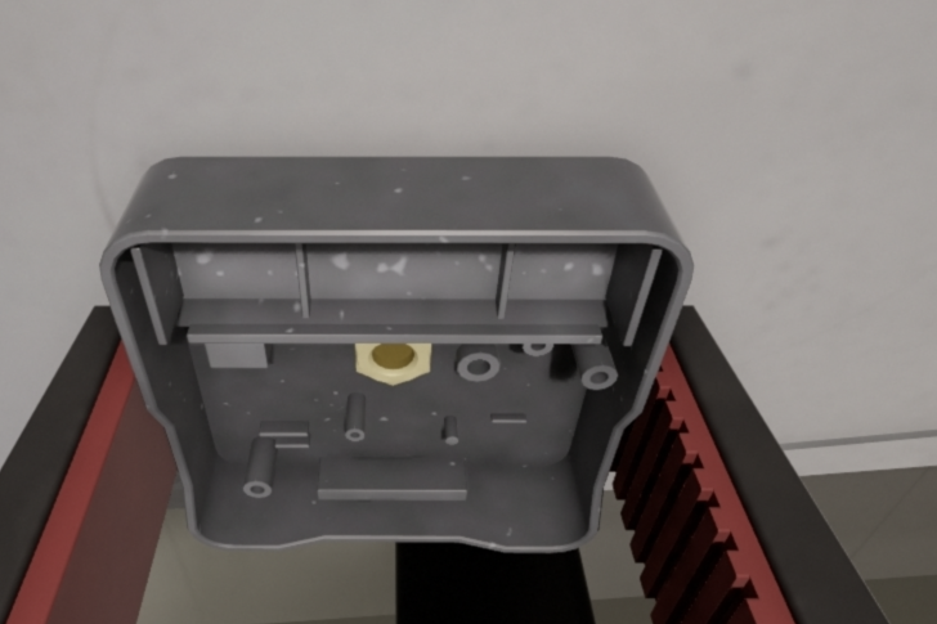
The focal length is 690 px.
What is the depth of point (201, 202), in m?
0.065
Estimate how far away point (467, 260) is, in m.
0.076
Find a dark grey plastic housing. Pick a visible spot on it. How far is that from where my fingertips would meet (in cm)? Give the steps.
Where the fingertips would meet: pixel (392, 364), depth ≈ 9.0 cm
Dark grey plastic housing: pixel (274, 416), depth ≈ 9.9 cm
Ahead = object depth - fingertip depth = 9.9 - 9.0 = 0.9 cm
Right of the fingertips ≈ -1.7 cm
Down from the fingertips ≈ 0.9 cm
Distance = sqrt(ahead^2 + right^2 + down^2) = sqrt(0.9^2 + (-1.7)^2 + 0.9^2) = 2.1 cm
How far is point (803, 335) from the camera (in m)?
0.110
